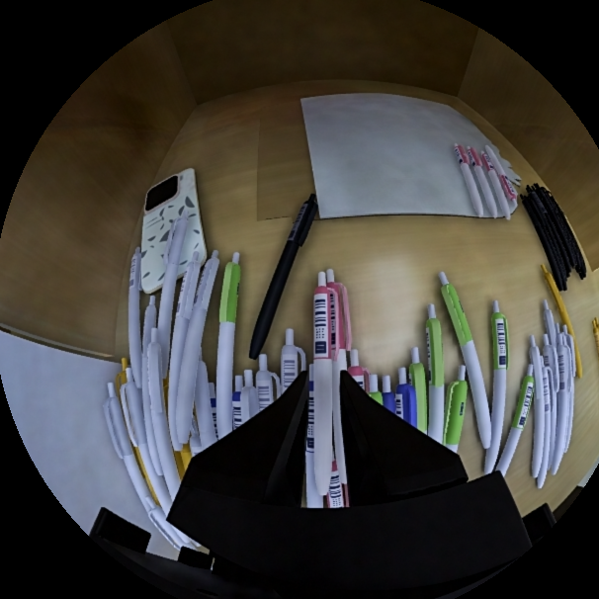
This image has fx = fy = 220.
Query: Tool tip moves 16 inches along its heading. Still short of point (368, 142) afterwards?
Result: no
Query: I want to touch point (465, 135). How should I move, in my own frame? I need it in inches. Roughly is fine. Spell it out.
Result: right by nine inches, then up by ten inches, then forward by ten inches
Query: left/right + up/down from the gripper's centerline to point (368, 142)
I need it in inches. Roughly is fine. Spell it out.
Result: right by two inches, then up by seven inches
Query: Is point (220, 337) positioned to the left or right of the gripper in this frame?
Result: left
Query: Along the gripper's pointing direction, would point (220, 337) lie beyond a 2.3 inches advance?
Result: no
